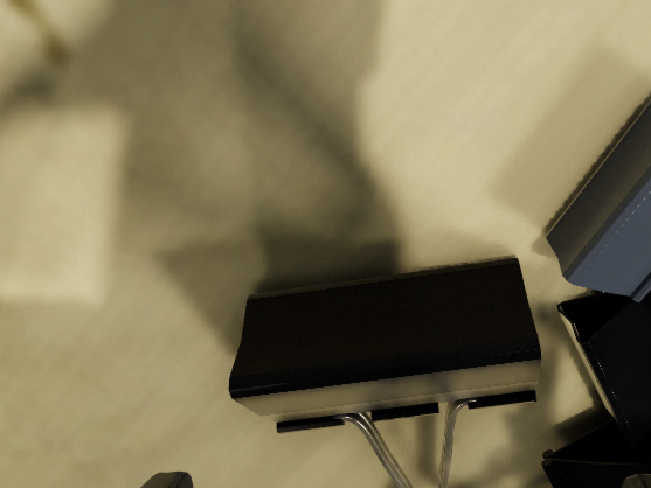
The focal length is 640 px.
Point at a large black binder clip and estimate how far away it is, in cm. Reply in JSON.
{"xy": [458, 358], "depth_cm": 10.3}
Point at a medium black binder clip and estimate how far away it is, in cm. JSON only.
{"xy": [649, 371], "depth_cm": 12.0}
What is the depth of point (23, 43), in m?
0.10
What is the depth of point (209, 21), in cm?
10.1
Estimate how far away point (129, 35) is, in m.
0.10
